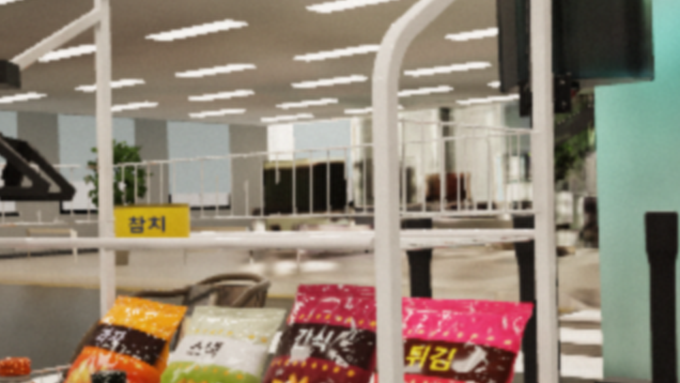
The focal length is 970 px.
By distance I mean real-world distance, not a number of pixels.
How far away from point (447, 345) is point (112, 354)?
1.603 feet

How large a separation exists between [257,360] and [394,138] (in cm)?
47.9

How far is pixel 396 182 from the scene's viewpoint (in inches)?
28.56

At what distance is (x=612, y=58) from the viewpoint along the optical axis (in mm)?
1899

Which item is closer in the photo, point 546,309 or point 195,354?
point 546,309

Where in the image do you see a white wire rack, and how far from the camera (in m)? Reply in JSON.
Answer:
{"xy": [385, 219], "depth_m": 0.719}

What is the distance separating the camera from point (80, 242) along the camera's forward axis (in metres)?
0.960

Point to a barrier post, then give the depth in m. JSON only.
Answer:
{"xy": [659, 326], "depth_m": 2.028}

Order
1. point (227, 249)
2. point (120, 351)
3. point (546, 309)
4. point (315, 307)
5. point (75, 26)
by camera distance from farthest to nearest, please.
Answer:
point (75, 26) → point (120, 351) → point (315, 307) → point (546, 309) → point (227, 249)

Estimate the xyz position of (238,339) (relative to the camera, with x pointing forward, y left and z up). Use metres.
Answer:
(1.137, 0.118, -0.173)

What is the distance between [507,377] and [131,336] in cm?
53.6

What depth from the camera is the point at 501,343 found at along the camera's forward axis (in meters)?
0.911

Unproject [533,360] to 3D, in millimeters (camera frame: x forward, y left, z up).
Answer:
(2216, -448, -391)

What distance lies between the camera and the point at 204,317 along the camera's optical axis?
1.214 meters

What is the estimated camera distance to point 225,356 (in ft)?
3.684

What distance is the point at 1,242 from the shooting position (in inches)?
41.40

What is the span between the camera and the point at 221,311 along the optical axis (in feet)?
3.973

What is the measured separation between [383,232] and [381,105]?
0.309ft

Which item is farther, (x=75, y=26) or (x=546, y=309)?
(x=75, y=26)
